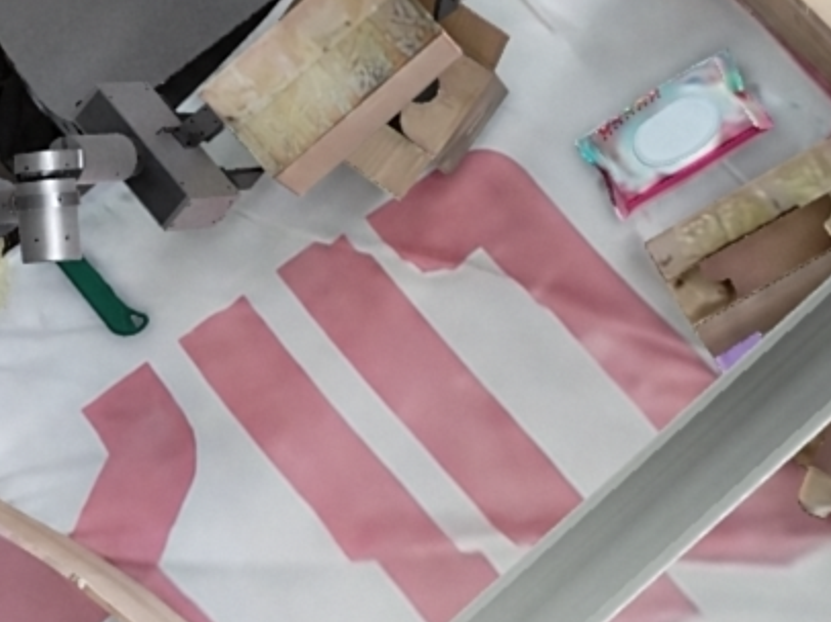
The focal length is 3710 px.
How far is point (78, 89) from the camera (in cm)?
413.3
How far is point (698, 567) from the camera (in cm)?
371.3
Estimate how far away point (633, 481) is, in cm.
162.8
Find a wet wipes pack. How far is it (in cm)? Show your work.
Location: (664, 121)
Edge pixels: (603, 177), (744, 90)
Size in pixels = √((744 − 603)² + (177 − 90)²) = 166 px
Actual size ≈ 16.4 cm
Distance from the camera = focal length × actual size ÷ size in pixels = 3710 × 16.4 ÷ 166 = 366.5 cm
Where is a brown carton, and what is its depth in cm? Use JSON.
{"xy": [289, 115], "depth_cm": 347.0}
